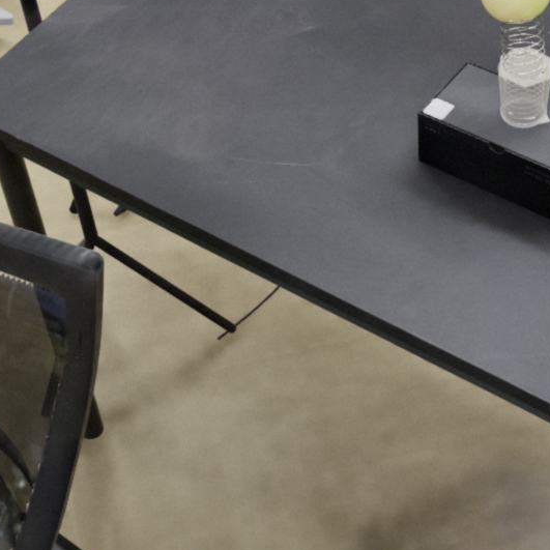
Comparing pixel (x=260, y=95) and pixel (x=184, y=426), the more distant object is pixel (x=184, y=426).
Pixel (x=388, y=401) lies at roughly 2.45m from the camera.
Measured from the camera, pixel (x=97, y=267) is 1.40m away.
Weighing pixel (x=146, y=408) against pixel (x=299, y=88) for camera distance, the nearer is pixel (x=299, y=88).
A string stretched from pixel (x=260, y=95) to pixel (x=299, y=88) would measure 0.05m.
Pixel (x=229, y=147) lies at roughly 1.81m from the camera.
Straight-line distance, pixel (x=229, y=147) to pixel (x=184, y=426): 0.76m.
